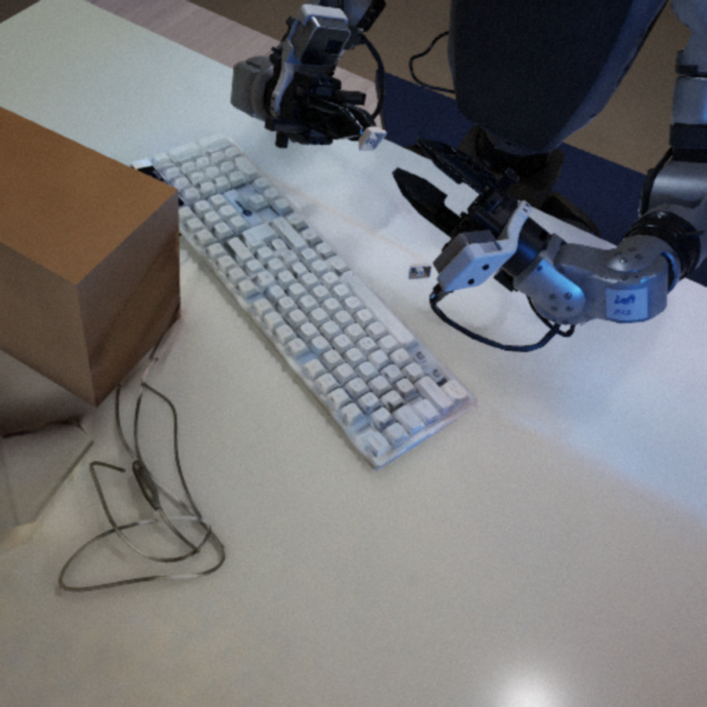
Tell me how far it is between the white keyboard seen at (390,420) and point (666,178). Roughly is fine. Write numbers in words.
=> thirty-four centimetres
does the white keyboard seen at (390,420) exceed 36 centimetres in distance from the camera
(yes/no)
=> yes
Tell me how far into the scene point (666,178) sits, measured from the camera. Roughly is fine. Write numbers in words.
=> sixty-eight centimetres
From where this photo was taken, how far away is point (26,271)? Roughly is fine. Write numbers in words.
=> fifty-six centimetres
Estimate depth: point (42,286). Roughly is fine. Write numbers in words.
=> fifty-six centimetres
